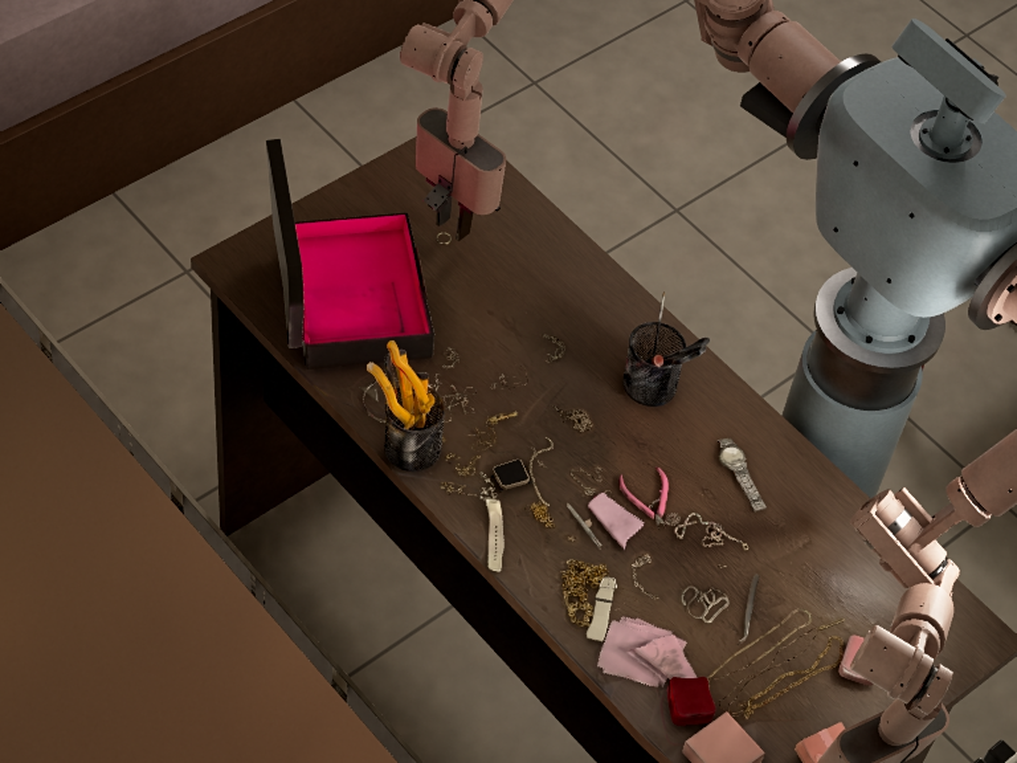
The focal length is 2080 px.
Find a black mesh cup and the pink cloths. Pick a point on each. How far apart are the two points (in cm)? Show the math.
Black mesh cup: at (407, 455), depth ≈ 288.4 cm
Pink cloths: at (641, 669), depth ≈ 275.5 cm
Gap in the image plane ≈ 42.3 cm
Depth gap = 288.4 - 275.5 = 12.9 cm
Straight-line distance = sqrt(gap in the image plane^2 + depth gap^2) = sqrt(42.3^2 + 12.9^2) = 44.2 cm
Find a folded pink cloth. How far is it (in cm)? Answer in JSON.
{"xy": [668, 656], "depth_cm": 276.4}
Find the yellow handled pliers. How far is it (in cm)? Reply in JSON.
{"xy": [399, 362], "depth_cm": 279.6}
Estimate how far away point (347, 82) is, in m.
4.407
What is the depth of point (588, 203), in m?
4.259
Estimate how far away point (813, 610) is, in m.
2.839
